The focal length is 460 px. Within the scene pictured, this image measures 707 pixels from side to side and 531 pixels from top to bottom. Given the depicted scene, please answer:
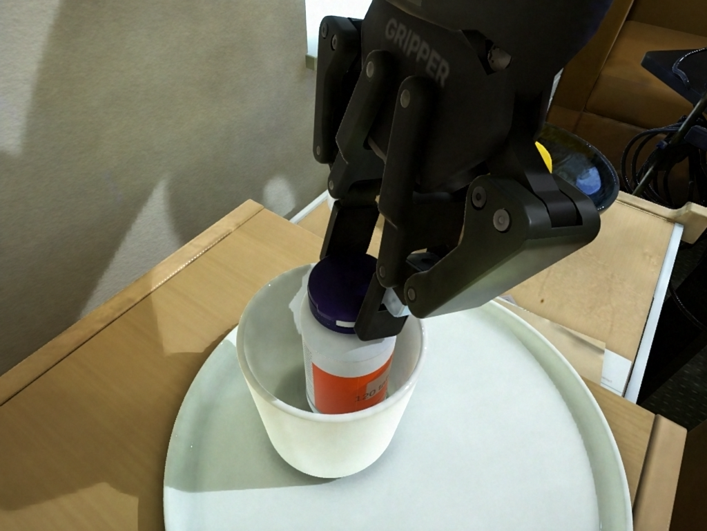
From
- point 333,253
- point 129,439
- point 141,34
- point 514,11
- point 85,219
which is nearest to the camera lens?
point 514,11

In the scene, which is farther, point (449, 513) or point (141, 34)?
point (141, 34)

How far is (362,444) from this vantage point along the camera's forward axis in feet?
0.724

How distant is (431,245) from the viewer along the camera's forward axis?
160 mm

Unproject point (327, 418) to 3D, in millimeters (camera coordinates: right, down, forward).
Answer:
(-11, 64, 191)

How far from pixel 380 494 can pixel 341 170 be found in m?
0.187

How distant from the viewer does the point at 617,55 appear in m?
1.470

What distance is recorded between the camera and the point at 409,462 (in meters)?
0.276

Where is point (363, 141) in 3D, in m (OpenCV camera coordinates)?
(0.004, -0.046, 0.169)

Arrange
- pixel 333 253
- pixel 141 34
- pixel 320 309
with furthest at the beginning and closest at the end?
pixel 141 34
pixel 333 253
pixel 320 309

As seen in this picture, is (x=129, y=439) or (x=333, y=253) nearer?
(x=333, y=253)

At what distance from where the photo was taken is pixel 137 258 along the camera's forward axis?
493 mm

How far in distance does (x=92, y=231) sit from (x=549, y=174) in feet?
1.416

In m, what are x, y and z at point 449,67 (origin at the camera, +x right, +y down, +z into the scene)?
(0.026, -0.054, 0.125)

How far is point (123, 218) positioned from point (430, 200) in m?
0.395

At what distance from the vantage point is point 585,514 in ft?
0.855

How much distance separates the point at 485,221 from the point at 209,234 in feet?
1.102

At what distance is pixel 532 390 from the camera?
1.025ft

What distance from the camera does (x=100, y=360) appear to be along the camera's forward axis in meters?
0.322

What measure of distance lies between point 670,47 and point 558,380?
173.0 centimetres

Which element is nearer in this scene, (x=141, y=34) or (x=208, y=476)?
(x=208, y=476)

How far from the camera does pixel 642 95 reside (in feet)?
4.507

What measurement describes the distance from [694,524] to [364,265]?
0.409m
